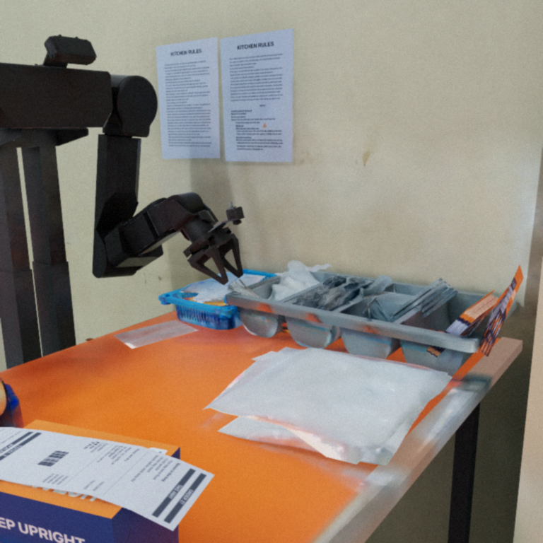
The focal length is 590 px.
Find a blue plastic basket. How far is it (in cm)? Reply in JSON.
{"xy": [216, 318], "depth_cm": 123.3}
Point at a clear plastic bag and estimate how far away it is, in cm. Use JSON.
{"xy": [132, 340], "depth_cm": 117.9}
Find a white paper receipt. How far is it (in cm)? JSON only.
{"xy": [146, 482], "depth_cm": 50.9}
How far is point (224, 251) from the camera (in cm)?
123.0
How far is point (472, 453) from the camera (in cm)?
121.0
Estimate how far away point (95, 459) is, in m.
0.539
